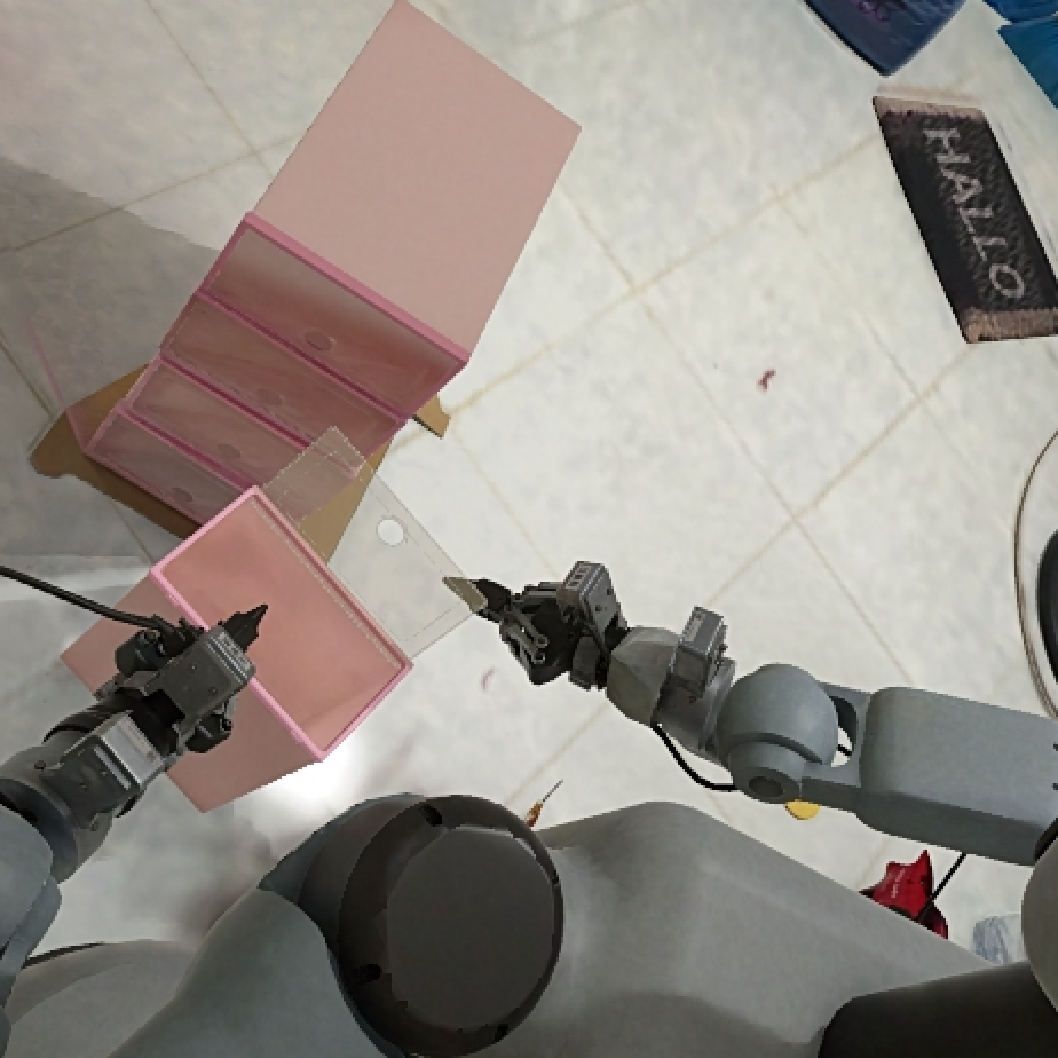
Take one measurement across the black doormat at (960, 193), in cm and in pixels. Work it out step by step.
Physical size ≈ 48.0 cm
Endpoints: (922, 103), (1023, 338)
Apparent size = √((1023 − 922)² + (338 − 103)²) = 256 px
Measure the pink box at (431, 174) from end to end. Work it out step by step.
Physical size ≈ 31.7 cm
Endpoints: (309, 359), (501, 71)
Apparent size = √((501 − 309)² + (359 − 71)²) = 346 px
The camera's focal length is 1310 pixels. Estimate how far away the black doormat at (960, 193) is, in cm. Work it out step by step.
Distance from the camera = focal length × physical size / apparent size = 1310 × 48.0 / 256 = 245.6 cm
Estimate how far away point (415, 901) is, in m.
0.522
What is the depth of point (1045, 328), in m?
2.383
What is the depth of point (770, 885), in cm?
60.6
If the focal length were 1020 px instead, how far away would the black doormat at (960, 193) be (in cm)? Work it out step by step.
Distance from the camera = focal length × physical size / apparent size = 1020 × 48.0 / 256 = 191.2 cm
